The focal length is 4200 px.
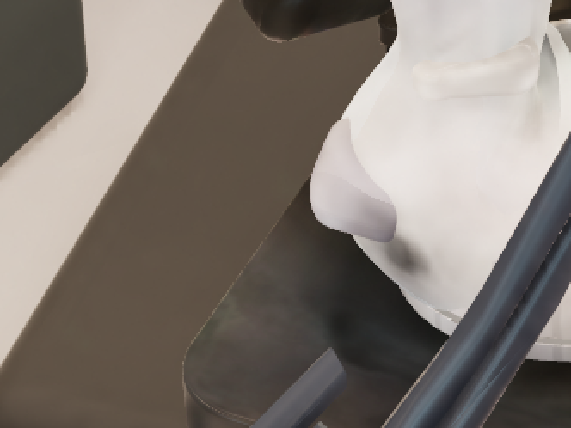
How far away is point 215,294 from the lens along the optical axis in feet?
6.003

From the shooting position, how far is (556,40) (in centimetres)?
91.2

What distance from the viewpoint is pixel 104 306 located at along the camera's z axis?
1.826 metres

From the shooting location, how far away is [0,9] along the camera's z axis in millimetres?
2054

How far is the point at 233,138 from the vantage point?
1.908 meters

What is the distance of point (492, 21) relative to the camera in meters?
0.883

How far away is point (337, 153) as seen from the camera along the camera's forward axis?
91.3 cm

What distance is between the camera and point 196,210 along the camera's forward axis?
6.140 ft

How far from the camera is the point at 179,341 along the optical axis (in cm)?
180.8

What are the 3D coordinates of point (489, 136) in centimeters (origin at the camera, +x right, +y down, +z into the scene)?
(4.4, -1.7, 89.9)
